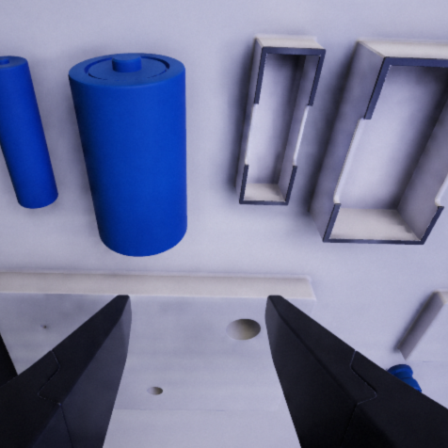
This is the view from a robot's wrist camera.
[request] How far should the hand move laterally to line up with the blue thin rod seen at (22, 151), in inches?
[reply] Something like 2.3 in left.
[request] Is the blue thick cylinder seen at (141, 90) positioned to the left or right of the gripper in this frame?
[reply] Left, I think.
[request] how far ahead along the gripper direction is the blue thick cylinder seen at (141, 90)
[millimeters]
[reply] Looks like 6 mm.
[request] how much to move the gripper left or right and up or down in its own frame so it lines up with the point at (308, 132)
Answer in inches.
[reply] You'd move 1.6 in right and 1.7 in up.
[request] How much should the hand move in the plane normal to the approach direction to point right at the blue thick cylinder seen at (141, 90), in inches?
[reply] It's 0.6 in left and 2.6 in up.
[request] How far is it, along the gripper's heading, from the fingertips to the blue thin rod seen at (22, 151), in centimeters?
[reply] Roughly 2.6 cm.
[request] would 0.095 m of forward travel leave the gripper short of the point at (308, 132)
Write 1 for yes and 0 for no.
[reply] 0
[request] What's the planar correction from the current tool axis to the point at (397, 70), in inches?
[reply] The gripper should go 2.5 in right and 2.6 in up.
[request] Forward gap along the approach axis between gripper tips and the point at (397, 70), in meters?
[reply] I'd say 0.039 m.
